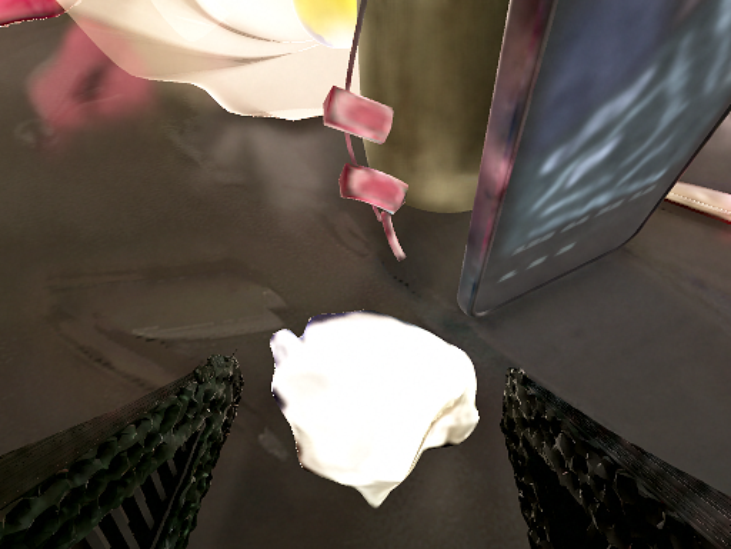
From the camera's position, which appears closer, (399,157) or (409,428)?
(409,428)

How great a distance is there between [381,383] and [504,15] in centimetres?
9.3

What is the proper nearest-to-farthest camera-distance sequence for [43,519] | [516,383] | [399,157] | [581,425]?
1. [43,519]
2. [581,425]
3. [516,383]
4. [399,157]

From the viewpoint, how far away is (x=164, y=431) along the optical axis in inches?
2.74

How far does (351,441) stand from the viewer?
8.4 centimetres

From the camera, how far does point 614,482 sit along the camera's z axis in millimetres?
54

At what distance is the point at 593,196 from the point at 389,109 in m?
0.065

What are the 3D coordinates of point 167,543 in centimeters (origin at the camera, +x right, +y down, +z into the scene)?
(-4.4, 6.0, 7.3)

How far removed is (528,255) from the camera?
0.346ft

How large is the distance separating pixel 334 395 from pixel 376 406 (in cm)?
1.1

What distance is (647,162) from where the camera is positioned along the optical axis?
0.309 feet

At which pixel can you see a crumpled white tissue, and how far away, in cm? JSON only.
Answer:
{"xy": [367, 365], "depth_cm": 9.2}

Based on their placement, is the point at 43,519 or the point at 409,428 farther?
the point at 409,428

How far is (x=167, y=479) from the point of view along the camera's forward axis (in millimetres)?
79

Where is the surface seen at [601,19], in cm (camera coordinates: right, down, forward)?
(3.9, -4.2, 5.4)

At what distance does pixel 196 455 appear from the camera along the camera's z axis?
8.3cm

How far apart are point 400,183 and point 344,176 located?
1.8cm

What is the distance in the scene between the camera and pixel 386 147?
12.5 cm
